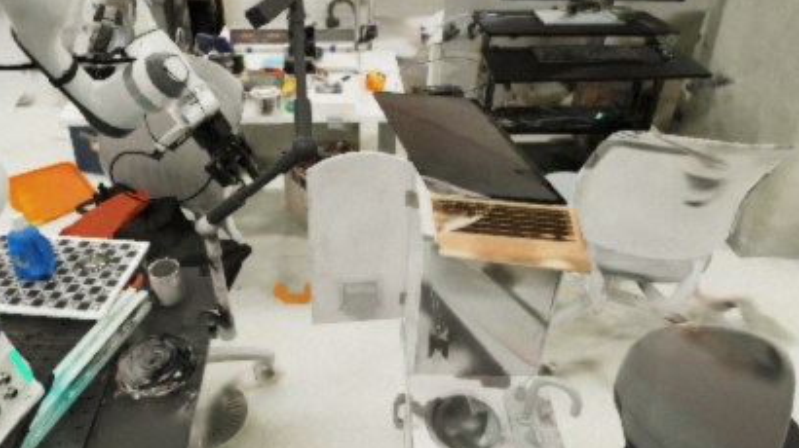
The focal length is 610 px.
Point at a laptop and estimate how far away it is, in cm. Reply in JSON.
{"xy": [447, 143], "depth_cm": 125.3}
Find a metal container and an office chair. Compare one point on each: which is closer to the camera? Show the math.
Metal container: at (162, 287), depth ≈ 108.0 cm
Office chair: at (659, 203), depth ≈ 156.7 cm
Comparison: 108.0 < 156.7
Closer to the camera: metal container
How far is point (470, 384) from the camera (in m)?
1.350
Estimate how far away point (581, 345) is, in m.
2.048
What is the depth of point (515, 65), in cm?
231.1
